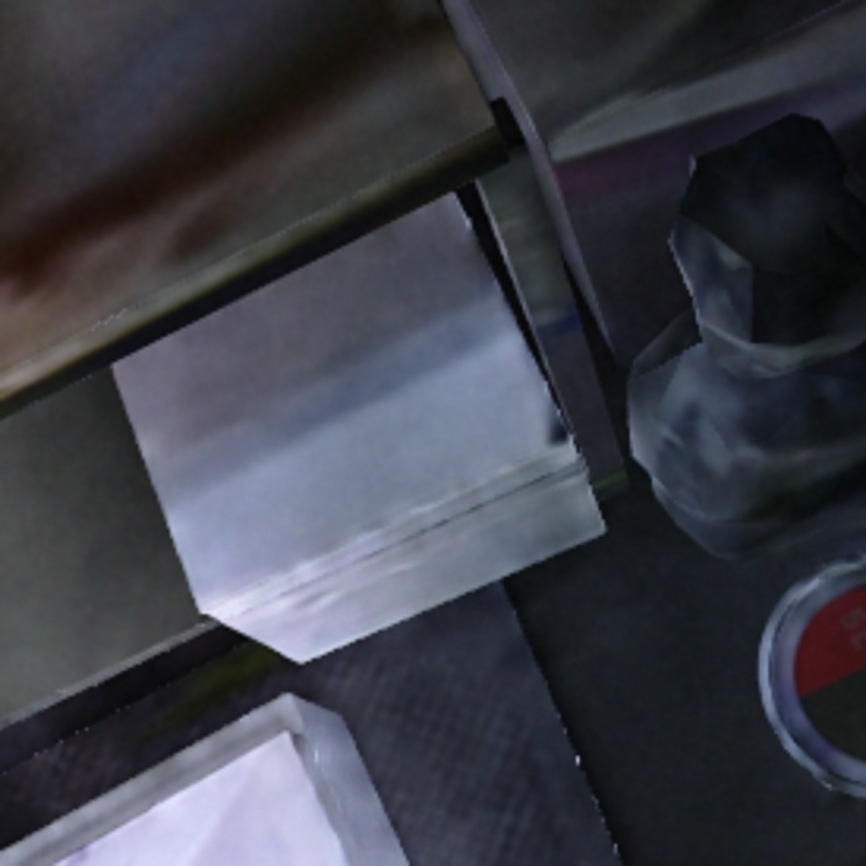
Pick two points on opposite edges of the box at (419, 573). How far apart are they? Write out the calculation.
True size ~ 30.7 cm
Edges: (264, 645), (593, 494)
Size in the image = sqrt((593 - 264)**2 + (645 - 494)**2) = 362 px
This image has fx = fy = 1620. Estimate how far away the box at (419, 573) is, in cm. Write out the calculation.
Depth = focal length * true size / size in the image = 1620 * 30.7 / 362 = 137.4 cm
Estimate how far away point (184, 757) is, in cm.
144.4
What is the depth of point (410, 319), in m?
1.260
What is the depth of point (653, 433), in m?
1.340
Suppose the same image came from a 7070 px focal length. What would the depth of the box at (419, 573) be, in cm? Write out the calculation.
Depth = focal length * true size / size in the image = 7070 * 30.7 / 362 = 599.6 cm
